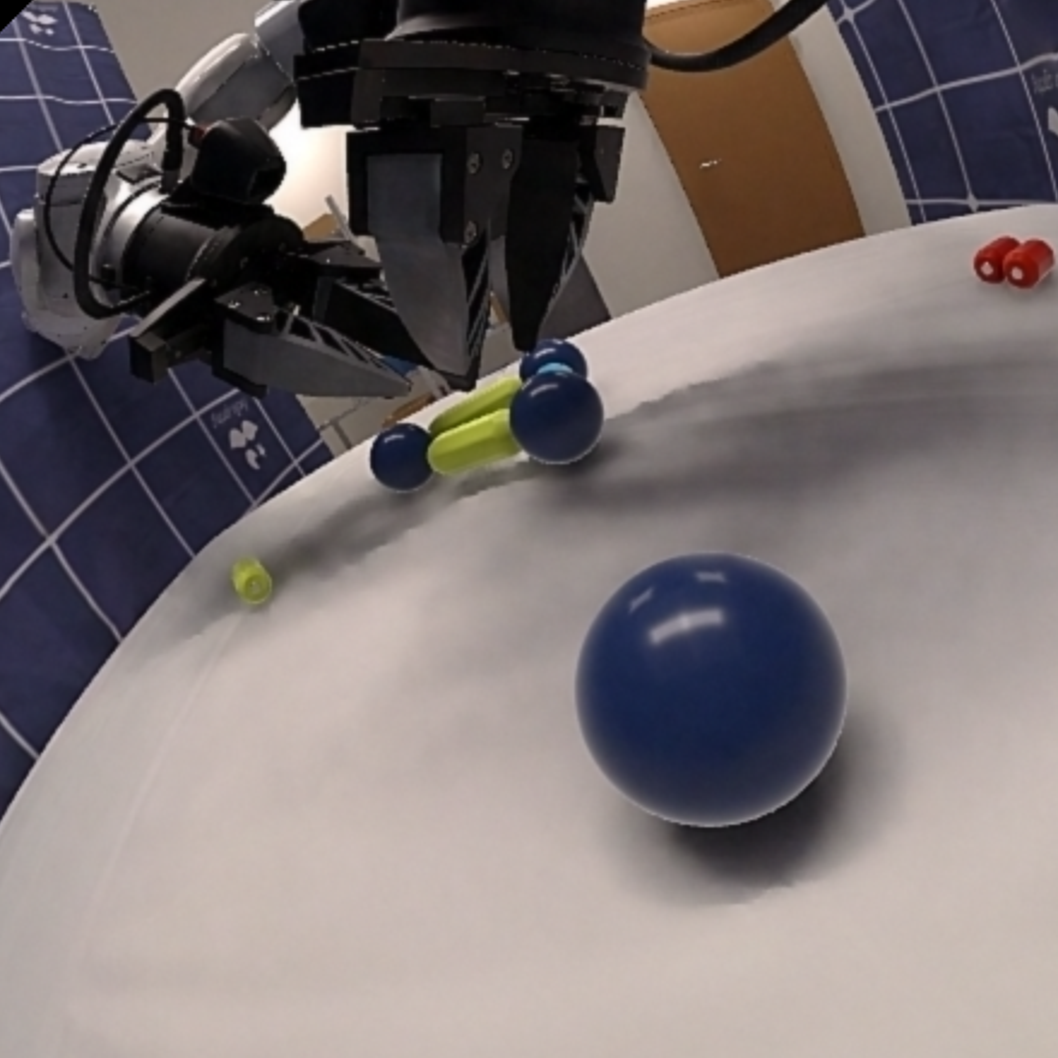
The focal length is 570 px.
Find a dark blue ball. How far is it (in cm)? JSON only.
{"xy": [693, 655], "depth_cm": 5.5}
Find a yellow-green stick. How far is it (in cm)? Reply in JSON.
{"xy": [453, 460], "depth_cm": 22.3}
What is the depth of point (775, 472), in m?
0.14
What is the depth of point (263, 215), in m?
0.18
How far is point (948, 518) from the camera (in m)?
0.10
